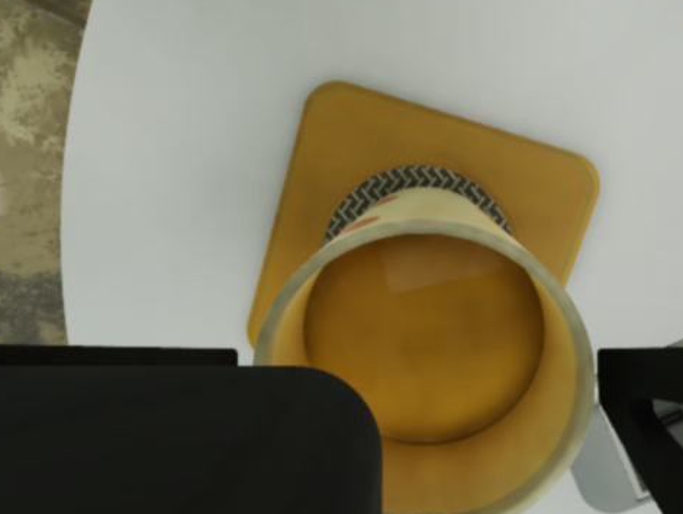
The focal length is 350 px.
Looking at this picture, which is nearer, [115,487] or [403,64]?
[115,487]

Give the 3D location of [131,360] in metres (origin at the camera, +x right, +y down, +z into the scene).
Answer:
(-0.035, 0.016, 0.078)

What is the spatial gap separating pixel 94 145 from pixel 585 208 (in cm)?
25.0

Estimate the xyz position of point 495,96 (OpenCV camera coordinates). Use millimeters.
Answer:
(76, -79, 148)

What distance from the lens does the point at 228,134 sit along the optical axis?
18.7 cm

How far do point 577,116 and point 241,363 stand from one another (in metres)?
0.220

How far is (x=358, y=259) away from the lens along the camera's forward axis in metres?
0.110

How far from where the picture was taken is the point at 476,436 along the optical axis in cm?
11.6

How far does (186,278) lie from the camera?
0.215 metres

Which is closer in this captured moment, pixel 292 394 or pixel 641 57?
pixel 292 394

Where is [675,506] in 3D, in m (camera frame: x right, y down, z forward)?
(0.065, 0.048, 0.064)

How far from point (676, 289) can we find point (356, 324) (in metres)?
0.171

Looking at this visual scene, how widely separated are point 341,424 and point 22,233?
4.589ft

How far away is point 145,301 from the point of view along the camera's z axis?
225 mm

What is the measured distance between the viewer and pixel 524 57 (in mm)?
139

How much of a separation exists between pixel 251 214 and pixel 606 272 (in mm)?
188

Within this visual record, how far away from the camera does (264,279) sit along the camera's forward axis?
201 millimetres

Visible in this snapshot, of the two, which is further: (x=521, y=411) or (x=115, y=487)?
(x=521, y=411)

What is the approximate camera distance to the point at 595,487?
0.621 feet

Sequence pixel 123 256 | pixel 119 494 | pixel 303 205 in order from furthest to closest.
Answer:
pixel 123 256
pixel 303 205
pixel 119 494

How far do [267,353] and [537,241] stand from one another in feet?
0.442

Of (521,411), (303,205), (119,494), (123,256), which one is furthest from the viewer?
(123,256)

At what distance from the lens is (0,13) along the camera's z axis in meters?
0.999
